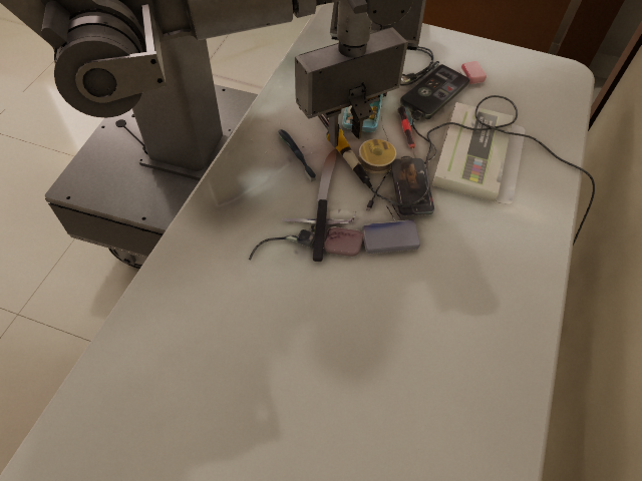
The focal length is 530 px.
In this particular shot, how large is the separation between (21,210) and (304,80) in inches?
55.26

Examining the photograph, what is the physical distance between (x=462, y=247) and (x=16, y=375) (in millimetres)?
1274

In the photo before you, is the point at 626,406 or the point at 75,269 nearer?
the point at 626,406

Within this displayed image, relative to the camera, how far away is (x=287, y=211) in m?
0.852

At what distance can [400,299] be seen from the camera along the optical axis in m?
0.768

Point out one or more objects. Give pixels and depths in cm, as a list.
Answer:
- black power bank (448, 86): 101.3 cm
- coiled black usb cable (410, 76): 103.1 cm
- pink rounded block (335, 246): 80.7 cm
- black phone (411, 182): 87.1 cm
- white screwdriver box (480, 173): 87.6 cm
- blue case (409, 239): 81.2 cm

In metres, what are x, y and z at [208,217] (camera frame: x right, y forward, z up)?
(-0.181, 0.840, 0.036)

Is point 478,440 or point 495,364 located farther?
point 495,364

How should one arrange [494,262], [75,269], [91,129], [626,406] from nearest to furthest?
[626,406] < [494,262] < [75,269] < [91,129]

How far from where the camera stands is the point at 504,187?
89.1cm

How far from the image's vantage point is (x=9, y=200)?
1771 millimetres

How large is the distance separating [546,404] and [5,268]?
1585 mm

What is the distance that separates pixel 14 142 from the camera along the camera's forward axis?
1.920 meters

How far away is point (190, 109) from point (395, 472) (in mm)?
865

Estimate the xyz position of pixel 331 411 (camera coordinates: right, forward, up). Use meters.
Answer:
(0.014, 0.674, -0.220)

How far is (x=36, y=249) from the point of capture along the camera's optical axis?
1667 millimetres

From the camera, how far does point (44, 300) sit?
1568mm

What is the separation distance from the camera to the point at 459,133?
0.928 metres
